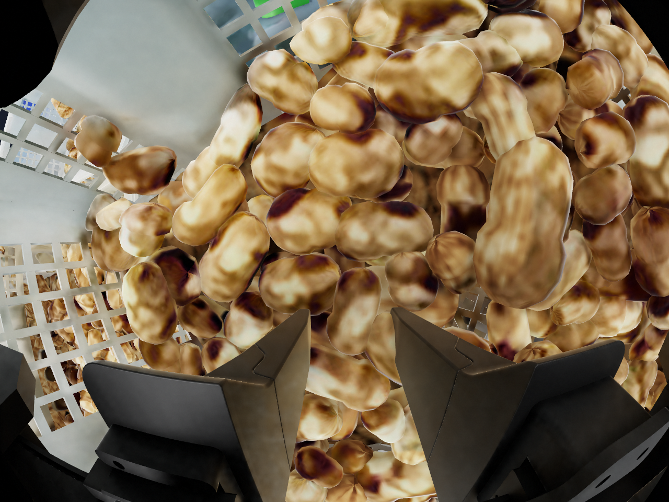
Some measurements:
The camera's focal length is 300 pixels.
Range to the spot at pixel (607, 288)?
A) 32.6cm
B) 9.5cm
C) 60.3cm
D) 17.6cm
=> B) 9.5cm
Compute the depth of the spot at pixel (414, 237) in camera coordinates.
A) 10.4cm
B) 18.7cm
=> A) 10.4cm
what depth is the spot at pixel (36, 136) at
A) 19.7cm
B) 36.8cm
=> B) 36.8cm
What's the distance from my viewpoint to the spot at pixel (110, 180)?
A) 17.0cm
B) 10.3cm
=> B) 10.3cm
